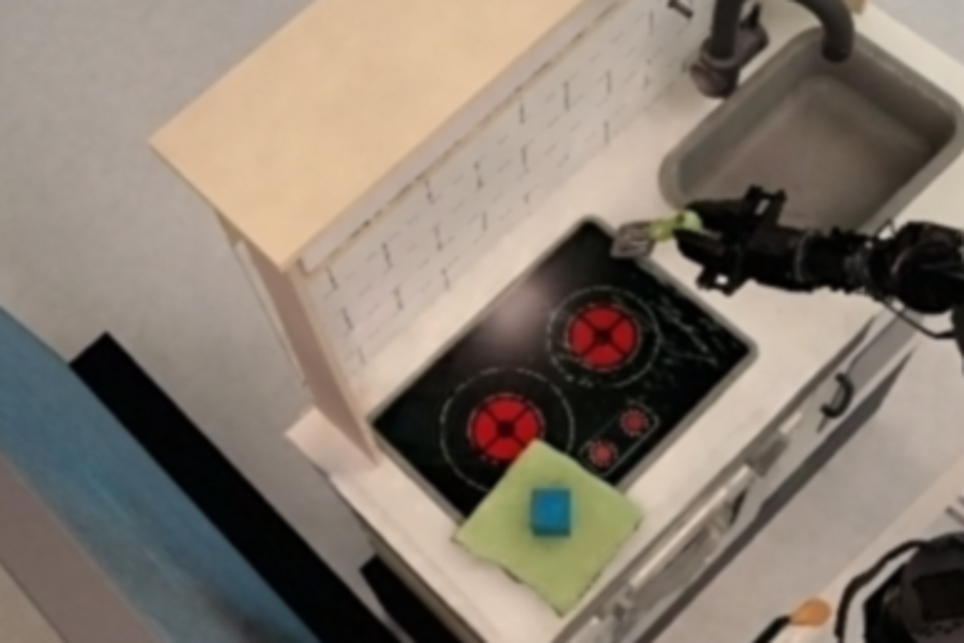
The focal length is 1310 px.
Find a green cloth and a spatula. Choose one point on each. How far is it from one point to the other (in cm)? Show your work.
Green cloth: at (556, 566), depth ≈ 101.0 cm
Spatula: at (691, 220), depth ≈ 102.2 cm
Difference in the image plane ≈ 28.9 cm
Depth difference = 102.2 − 101.0 = 1.2 cm
Straight-line distance = √(difference in the image plane² + depth difference²) = √(28.9² + 1.2²) = 28.9 cm
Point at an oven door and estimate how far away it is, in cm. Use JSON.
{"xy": [653, 596], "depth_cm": 115.3}
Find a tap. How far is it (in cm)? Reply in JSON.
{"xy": [721, 71], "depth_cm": 113.2}
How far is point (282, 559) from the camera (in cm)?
175.0
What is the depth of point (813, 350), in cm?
107.0
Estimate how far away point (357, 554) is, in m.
1.747
